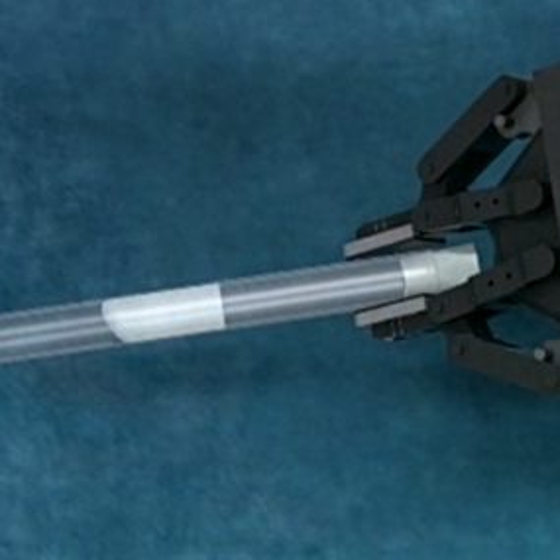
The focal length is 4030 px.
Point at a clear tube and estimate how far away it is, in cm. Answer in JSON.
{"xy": [91, 323], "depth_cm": 163.4}
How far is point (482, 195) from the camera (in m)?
1.594
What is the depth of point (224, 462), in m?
1.686
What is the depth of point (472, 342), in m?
1.595
